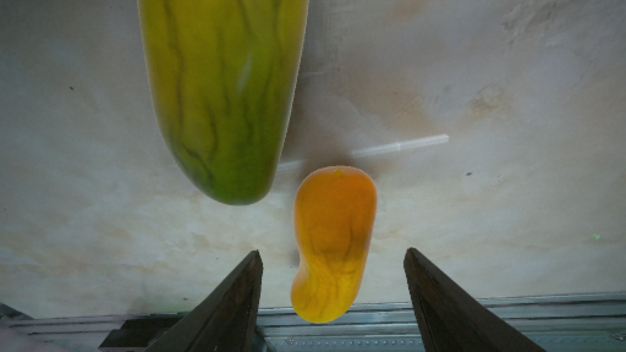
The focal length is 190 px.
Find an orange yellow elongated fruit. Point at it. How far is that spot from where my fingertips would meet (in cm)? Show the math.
Where the fingertips would meet: pixel (331, 259), depth ~ 9.8 cm
Orange yellow elongated fruit: pixel (328, 262), depth ~ 9.6 cm
Ahead = object depth - fingertip depth = 9.6 - 9.8 = -0.2 cm
Right of the fingertips ~ -0.1 cm
Down from the fingertips ~ 0.1 cm
Straight-line distance = sqrt(ahead**2 + right**2 + down**2) = sqrt((-0.2)**2 + (-0.1)**2 + 0.1**2) = 0.2 cm
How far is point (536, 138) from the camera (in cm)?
9.9
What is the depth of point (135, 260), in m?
0.180
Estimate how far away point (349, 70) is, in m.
0.087
